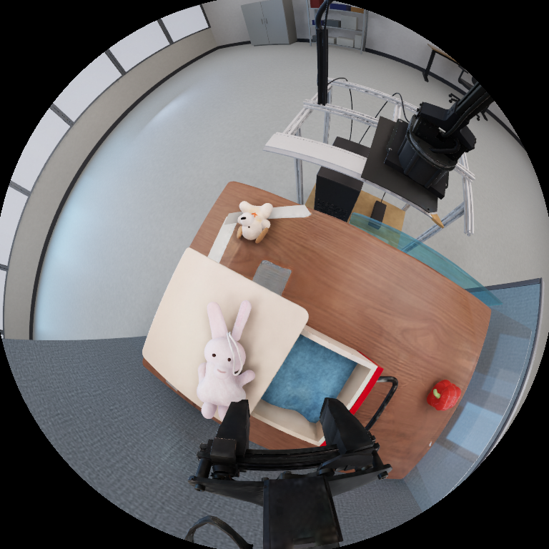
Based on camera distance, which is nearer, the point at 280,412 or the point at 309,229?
the point at 280,412

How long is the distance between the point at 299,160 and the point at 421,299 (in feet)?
1.580

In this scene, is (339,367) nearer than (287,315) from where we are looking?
No

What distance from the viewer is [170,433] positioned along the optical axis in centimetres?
18.0

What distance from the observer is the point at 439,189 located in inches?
9.52

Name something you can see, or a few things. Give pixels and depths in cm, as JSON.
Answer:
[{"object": "drawer", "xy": [357, 385], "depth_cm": 17.0}, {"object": "pink rabbit doll", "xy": [219, 361], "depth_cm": 14.5}, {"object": "puppy doll", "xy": [251, 231], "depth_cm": 27.6}, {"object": "red pepper", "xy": [449, 394], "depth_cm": 16.7}]

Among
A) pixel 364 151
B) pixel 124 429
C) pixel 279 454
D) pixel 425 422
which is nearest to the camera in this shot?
pixel 279 454

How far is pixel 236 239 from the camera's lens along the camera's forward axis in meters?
0.306

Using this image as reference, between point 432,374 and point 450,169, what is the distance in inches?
13.51

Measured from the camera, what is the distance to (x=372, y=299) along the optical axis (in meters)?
0.258

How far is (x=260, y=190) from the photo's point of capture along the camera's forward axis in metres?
0.318

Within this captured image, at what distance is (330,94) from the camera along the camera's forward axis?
1.438 feet

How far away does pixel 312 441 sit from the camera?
0.156 metres

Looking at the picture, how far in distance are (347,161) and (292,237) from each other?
189 millimetres

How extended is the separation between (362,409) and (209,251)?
1.181 feet

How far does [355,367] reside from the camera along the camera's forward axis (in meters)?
0.204

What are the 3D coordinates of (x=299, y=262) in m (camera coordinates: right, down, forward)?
(0.038, -0.017, 0.284)

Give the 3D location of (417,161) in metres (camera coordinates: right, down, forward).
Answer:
(0.234, -0.186, 0.218)
